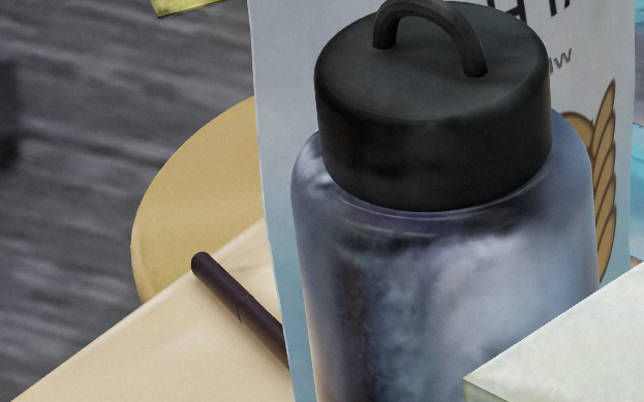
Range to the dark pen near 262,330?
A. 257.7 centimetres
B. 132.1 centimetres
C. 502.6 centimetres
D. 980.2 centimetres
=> B
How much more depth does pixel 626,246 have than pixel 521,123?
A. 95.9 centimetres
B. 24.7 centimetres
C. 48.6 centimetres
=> B
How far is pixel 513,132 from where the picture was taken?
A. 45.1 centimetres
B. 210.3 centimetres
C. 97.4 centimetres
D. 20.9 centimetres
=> C
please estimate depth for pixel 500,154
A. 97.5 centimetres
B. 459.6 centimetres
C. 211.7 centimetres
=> A
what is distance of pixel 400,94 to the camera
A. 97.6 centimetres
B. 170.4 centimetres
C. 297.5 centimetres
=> A
